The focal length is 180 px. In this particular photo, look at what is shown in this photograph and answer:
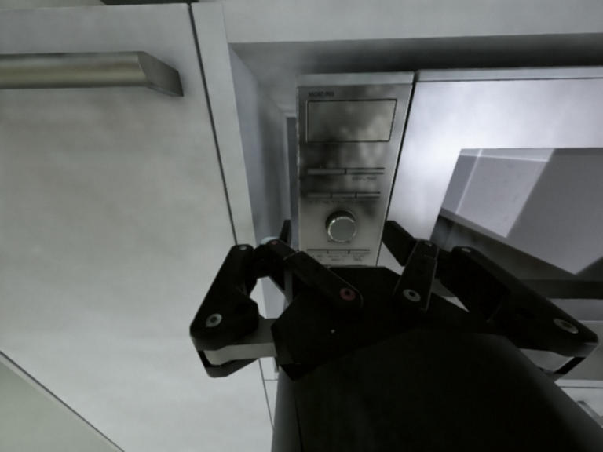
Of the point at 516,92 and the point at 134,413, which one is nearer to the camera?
the point at 516,92

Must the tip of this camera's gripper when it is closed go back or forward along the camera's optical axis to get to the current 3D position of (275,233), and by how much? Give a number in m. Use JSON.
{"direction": "forward", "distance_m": 0.115}

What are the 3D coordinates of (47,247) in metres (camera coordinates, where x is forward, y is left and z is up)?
(0.183, 0.263, -0.022)

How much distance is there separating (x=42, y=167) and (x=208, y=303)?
8.31 inches

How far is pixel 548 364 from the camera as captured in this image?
0.212 feet

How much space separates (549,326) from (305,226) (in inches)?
5.87

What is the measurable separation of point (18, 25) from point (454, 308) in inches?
11.41

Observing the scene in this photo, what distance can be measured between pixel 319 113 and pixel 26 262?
342 millimetres

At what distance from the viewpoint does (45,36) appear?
11.3 cm

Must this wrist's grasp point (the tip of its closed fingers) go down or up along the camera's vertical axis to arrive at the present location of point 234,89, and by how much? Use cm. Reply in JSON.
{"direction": "up", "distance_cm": 9.2}

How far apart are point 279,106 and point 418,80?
9.58 inches

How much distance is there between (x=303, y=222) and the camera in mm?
179

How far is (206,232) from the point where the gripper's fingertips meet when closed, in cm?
12.4

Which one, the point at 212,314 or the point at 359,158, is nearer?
the point at 212,314

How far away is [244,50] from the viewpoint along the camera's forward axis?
4.77 inches

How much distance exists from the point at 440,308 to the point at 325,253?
0.12 metres

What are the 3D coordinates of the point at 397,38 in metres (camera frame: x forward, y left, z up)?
(0.110, -0.060, 0.116)

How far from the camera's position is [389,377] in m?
0.03

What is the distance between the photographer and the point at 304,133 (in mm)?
145

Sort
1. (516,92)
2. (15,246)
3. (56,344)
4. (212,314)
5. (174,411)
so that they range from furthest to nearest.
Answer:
(174,411) → (56,344) → (15,246) → (516,92) → (212,314)

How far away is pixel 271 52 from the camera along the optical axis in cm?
12.5

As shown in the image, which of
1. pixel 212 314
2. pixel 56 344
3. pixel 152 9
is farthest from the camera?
pixel 56 344

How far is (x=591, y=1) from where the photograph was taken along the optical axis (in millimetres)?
101

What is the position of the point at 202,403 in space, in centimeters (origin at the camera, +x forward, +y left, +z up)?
(32.6, 18.2, -32.7)

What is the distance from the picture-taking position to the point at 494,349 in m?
0.04

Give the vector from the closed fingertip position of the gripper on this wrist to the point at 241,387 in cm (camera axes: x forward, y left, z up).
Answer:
(12.9, 13.3, -27.2)

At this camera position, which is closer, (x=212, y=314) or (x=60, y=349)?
(x=212, y=314)
